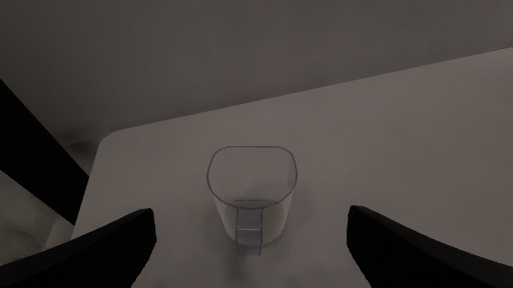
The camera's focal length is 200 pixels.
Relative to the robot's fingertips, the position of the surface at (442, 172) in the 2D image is higher.
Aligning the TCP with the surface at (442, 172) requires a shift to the right.
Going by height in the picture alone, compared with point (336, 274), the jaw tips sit higher.
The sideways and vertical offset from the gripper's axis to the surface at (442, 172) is 0.235 meters right and 0.022 meters down.
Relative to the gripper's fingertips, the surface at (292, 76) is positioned 0.072 meters right, 0.115 meters up and 0.315 meters forward.
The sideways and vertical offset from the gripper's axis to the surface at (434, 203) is 0.197 meters right and 0.045 meters down.
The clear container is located 0.022 meters from the end effector's fingertips.
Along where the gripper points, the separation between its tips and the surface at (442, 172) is 0.144 meters.
